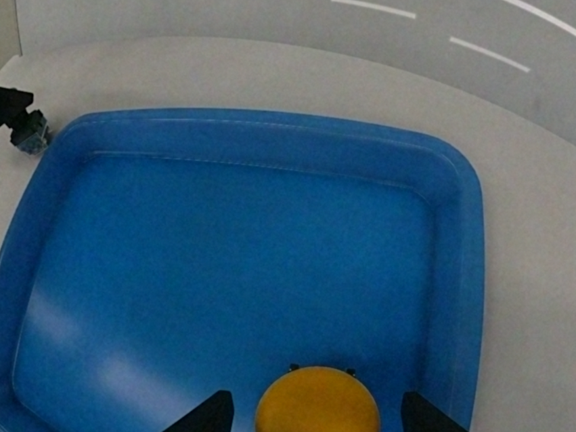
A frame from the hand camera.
Prompt: hmm, point (407, 378)... left of my hand or right?
Response: right

Prompt: Operator question: how far should I jog the arm left/right and up/down to center on point (277, 185) in inches?
Response: left 1.1, up 2.7

Prompt: Along the tool's pointing axis, how far past the tip is point (277, 185) in inches? Leave out the unit.
Response: 5.0

Prompt: According to the camera on the gripper, do we move up or down to point at point (76, 225)?
Response: up

Prompt: To grab point (76, 225), do I steer left or right?
Response: left

